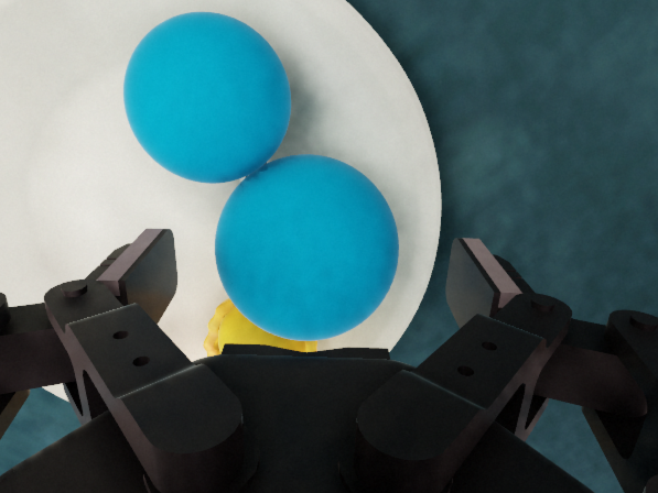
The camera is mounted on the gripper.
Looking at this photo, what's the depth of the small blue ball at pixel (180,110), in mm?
124

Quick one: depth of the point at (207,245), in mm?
194

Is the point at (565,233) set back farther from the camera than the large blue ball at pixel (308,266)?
Yes.

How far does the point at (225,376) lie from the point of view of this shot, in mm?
79

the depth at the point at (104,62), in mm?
164

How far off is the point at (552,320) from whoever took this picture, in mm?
98

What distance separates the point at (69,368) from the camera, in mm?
102

